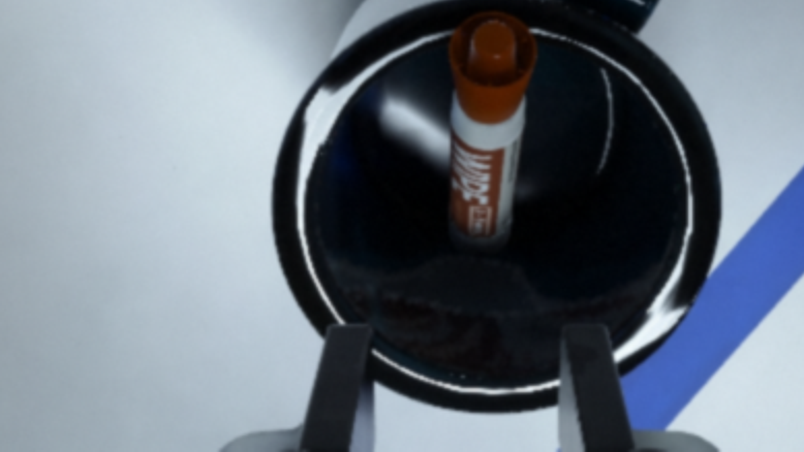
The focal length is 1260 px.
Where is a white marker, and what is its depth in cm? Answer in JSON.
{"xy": [488, 166], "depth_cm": 30.3}
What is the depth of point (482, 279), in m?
0.353
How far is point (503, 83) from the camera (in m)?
0.271
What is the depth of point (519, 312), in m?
0.333
